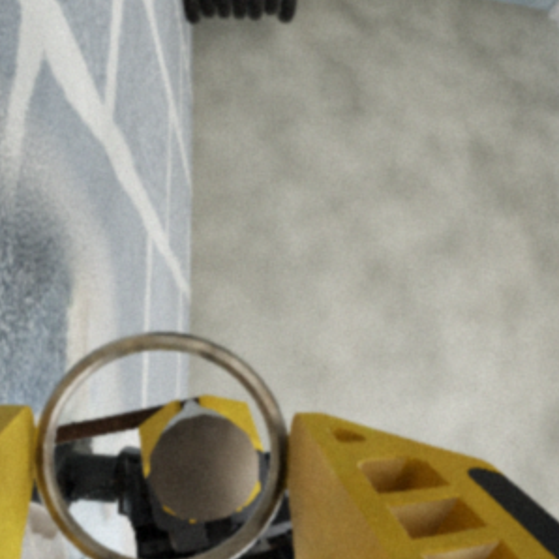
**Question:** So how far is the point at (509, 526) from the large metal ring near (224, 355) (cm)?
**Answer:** About 5.9 cm.

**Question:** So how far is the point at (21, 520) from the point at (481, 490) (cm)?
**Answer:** About 7.8 cm.

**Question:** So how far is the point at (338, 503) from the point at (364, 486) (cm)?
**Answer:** About 0.5 cm.

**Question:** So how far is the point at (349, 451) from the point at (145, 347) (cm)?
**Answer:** About 4.3 cm.

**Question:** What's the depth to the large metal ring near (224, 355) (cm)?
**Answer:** About 9.5 cm.

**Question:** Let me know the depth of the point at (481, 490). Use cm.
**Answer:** About 6.5 cm.

